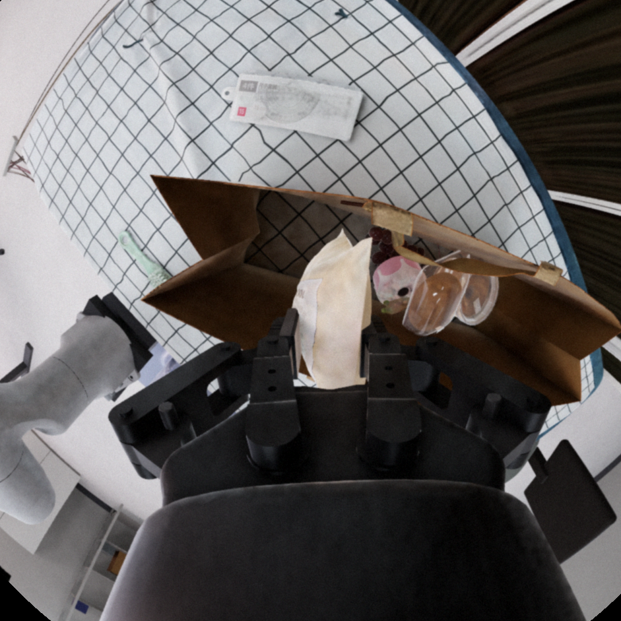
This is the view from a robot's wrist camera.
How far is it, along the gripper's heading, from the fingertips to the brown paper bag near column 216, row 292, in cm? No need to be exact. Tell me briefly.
Still 11 cm.
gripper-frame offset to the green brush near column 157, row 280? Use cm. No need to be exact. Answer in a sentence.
Go 27 cm to the left, 5 cm down and 27 cm forward.
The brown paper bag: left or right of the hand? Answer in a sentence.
Pretty sure it's left.
